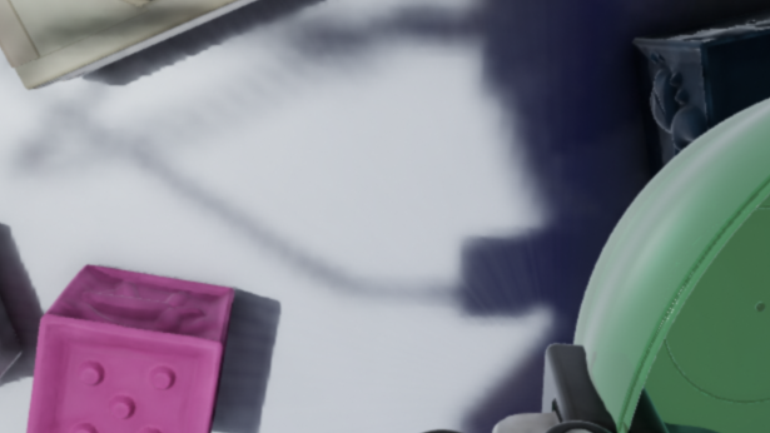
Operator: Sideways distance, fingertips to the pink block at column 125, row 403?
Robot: left 12.6 cm
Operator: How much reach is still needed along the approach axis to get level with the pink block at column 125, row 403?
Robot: approx. 7.3 cm
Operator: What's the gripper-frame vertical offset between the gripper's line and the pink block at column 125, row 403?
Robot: down 3.9 cm
